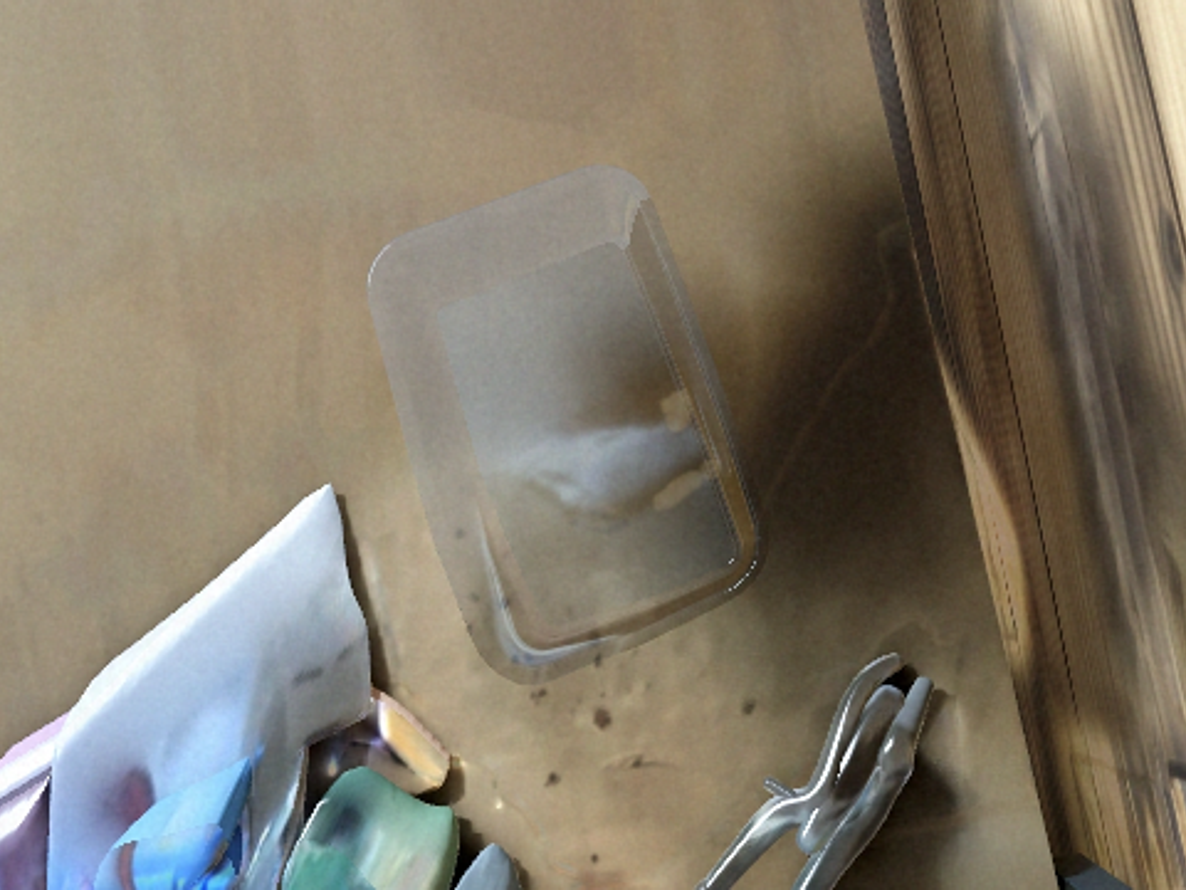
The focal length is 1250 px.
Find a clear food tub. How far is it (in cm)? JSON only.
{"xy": [537, 461], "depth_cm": 54.1}
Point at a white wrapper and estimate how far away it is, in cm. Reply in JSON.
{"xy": [305, 661], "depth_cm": 51.4}
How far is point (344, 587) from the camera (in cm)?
52.6
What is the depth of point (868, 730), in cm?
50.6
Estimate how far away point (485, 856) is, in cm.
50.8
